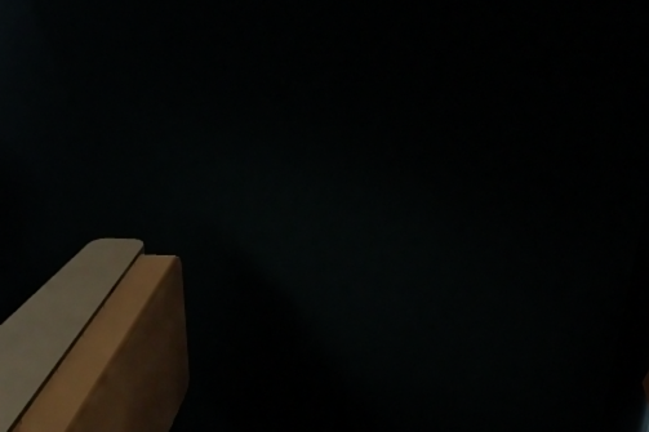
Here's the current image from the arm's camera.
Query: How much further along its pointing direction must the tool tip go to reach the level of the spot at pixel [124, 53]? Report lengths in cm. Return JSON.
Result: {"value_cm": 2.6}
Query: The spot at pixel [370, 66] is how far from the camera? Report lengths in cm. Return JSON.
Result: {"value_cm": 6.9}
Query: Find the left/right offset of the spot at pixel [370, 66] relative to the tips of the gripper. Report lengths in cm. Return JSON. Use signs: + is right.
Result: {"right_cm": -0.4}
